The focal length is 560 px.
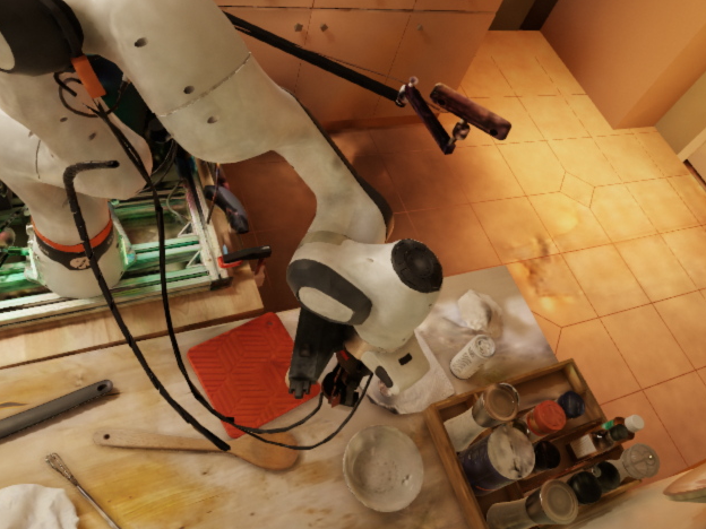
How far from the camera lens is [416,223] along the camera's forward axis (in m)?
2.573

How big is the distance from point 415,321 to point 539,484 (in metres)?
0.558

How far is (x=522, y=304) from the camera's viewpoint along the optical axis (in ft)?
4.235

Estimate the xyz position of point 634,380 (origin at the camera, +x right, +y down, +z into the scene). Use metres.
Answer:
(1.235, 0.509, 2.414)

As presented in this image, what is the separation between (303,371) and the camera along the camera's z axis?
70.8cm

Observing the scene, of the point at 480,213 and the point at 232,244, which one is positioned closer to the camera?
the point at 232,244

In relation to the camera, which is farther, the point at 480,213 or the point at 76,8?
the point at 480,213

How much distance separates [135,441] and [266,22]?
162.5 cm

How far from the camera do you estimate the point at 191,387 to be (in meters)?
0.696

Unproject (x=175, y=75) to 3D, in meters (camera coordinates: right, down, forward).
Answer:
(-0.152, -0.164, 0.489)

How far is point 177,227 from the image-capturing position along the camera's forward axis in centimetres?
121.6

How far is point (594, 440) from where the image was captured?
103.1 centimetres

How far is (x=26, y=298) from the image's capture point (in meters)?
1.017

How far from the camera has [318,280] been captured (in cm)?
63.4

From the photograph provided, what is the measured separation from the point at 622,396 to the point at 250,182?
184.3cm

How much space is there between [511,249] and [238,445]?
197.4cm
